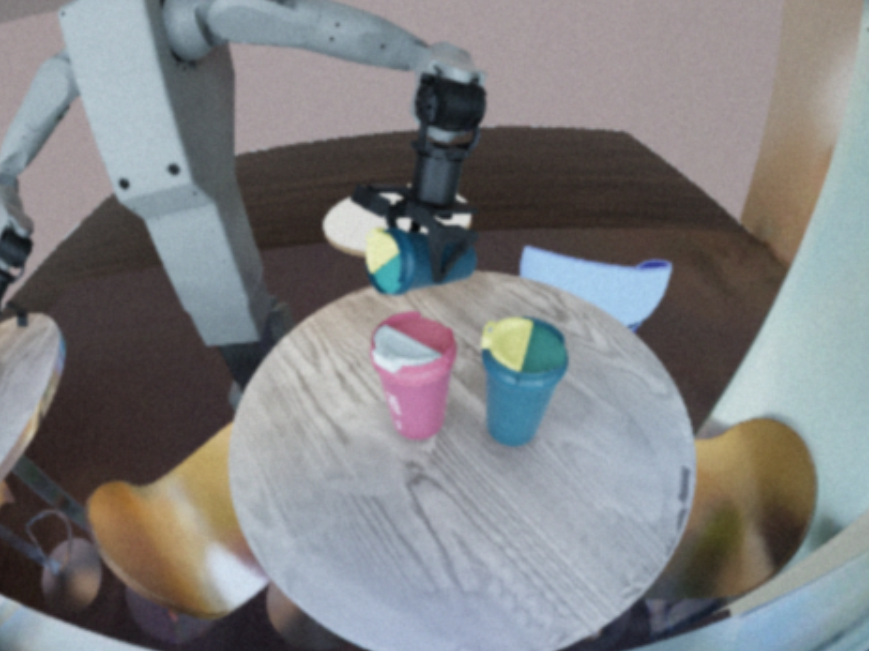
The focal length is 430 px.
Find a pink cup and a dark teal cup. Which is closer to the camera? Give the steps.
Pink cup: pixel (408, 408), depth ≈ 44.5 cm
Dark teal cup: pixel (468, 261), depth ≈ 57.0 cm
Compare the depths: 44.5 < 57.0
Answer: pink cup
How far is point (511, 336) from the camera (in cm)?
41.5
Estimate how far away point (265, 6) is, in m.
0.556
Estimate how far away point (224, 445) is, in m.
0.873
